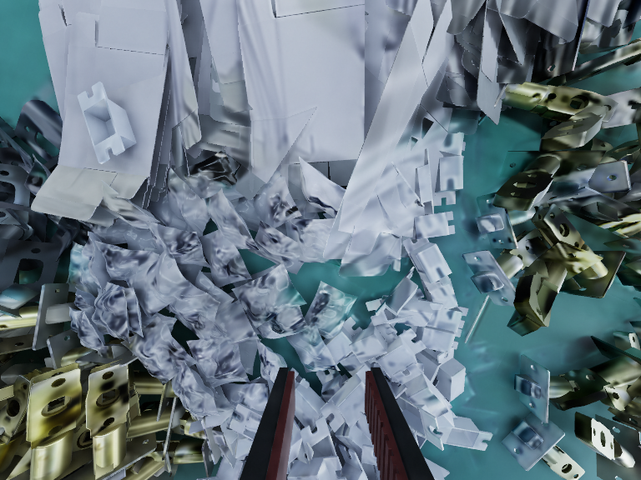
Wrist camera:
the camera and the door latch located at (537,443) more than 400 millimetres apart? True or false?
False.
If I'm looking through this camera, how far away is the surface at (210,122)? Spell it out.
One hundred seventy-four millimetres.
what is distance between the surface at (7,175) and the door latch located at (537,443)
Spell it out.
Six hundred twenty millimetres.
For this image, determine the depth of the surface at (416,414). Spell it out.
One hundred ninety millimetres.
